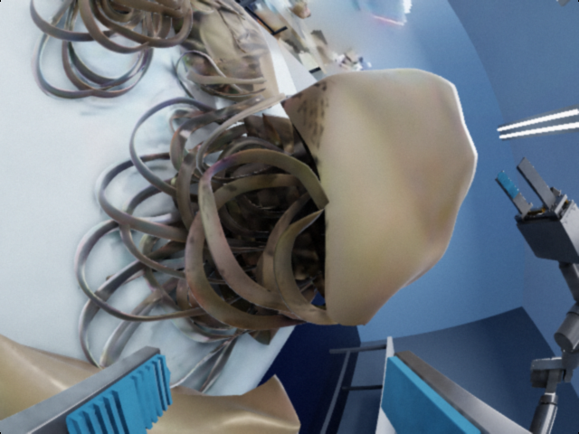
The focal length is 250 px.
what depth is the brown straps at 163,10 at
Report lengths in centimetres.

25.7 cm

Which is the far one, the spot at pixel 462,173 or the tan tote bag at 384,159?

the spot at pixel 462,173

Checking: how far is the spot at pixel 11,240 from the tan tote bag at 384,159? Report lengths in centimetres.

39.8 cm

